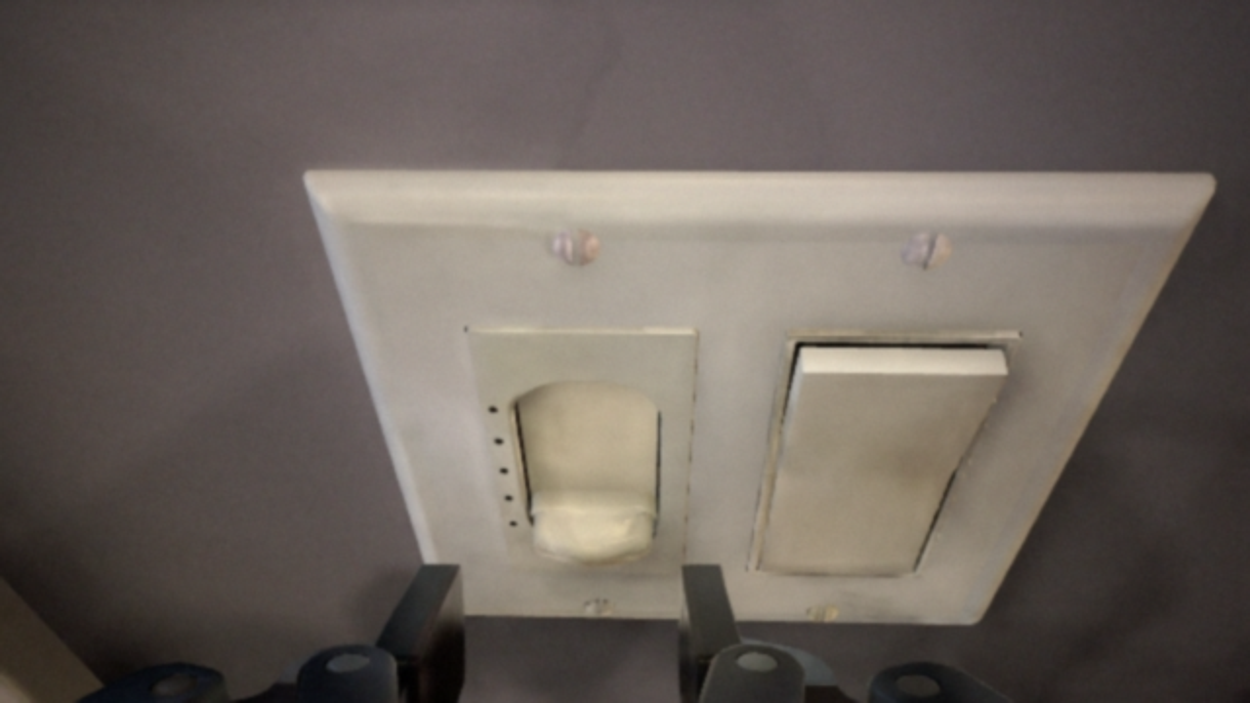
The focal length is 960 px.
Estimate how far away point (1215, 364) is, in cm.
14.6
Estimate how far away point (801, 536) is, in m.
0.173
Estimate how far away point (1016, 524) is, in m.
0.170
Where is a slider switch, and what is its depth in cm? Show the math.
Position in the image: (624, 536)
Edge pixels: (533, 528), (655, 528)
Apparent span = 655 − 533 = 122 px
Physical span ≈ 2.1 cm
Distance = focal length × physical span / apparent span = 960 × 2.1 / 122 = 16.5 cm
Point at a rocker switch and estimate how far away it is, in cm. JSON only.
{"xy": [885, 405], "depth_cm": 14.1}
